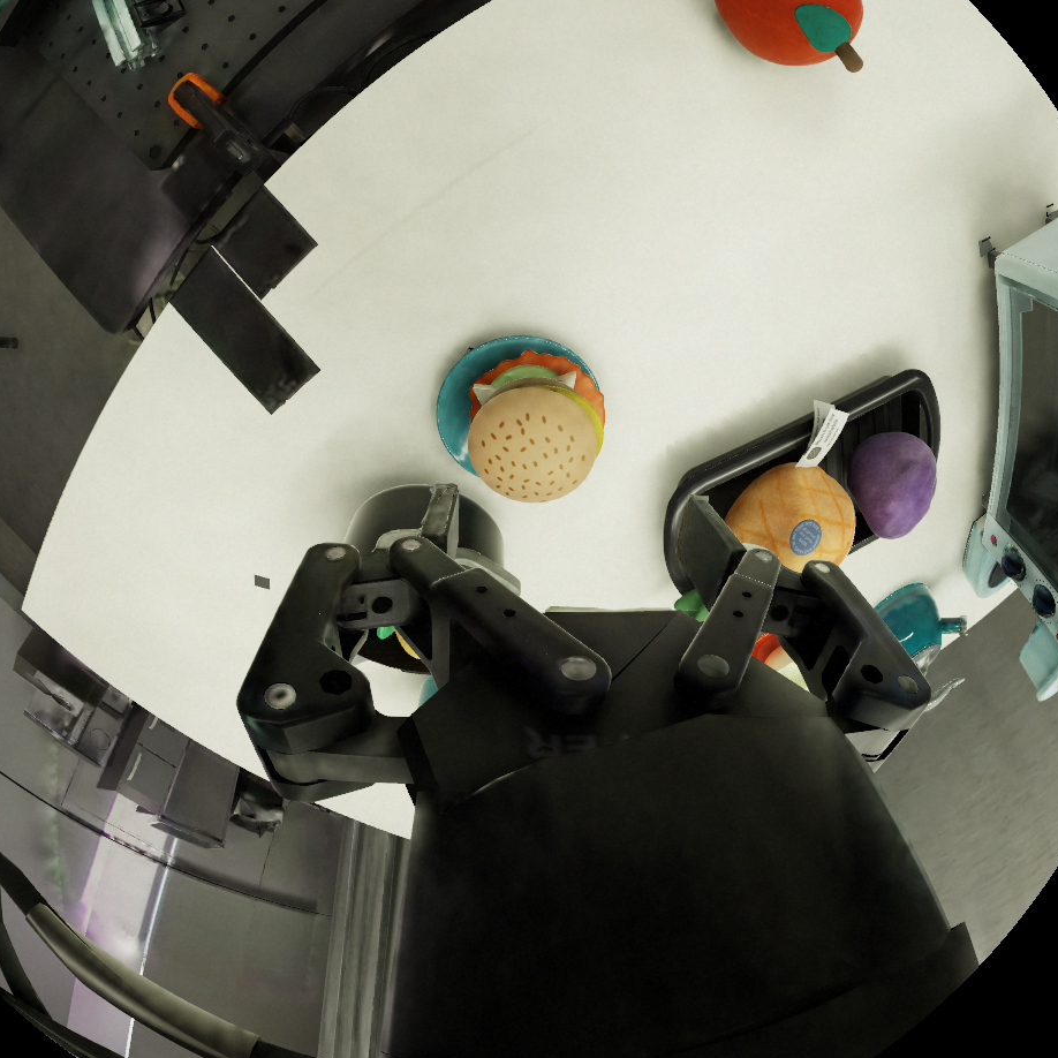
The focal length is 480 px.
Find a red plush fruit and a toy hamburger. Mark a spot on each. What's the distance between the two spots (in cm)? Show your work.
Red plush fruit: at (752, 25), depth ≈ 12.4 cm
Toy hamburger: at (544, 437), depth ≈ 22.4 cm
Offset across the image ≈ 22.3 cm
Depth offset = 22.4 - 12.4 = 10.0 cm
Straight-line distance = sqrt(offset across the image^2 + depth offset^2) = sqrt(22.3^2 + 10.0^2) = 24.4 cm
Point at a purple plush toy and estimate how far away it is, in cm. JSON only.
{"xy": [888, 471], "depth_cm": 23.8}
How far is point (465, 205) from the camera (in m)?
0.223
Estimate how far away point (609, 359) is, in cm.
26.9
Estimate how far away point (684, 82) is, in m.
0.173
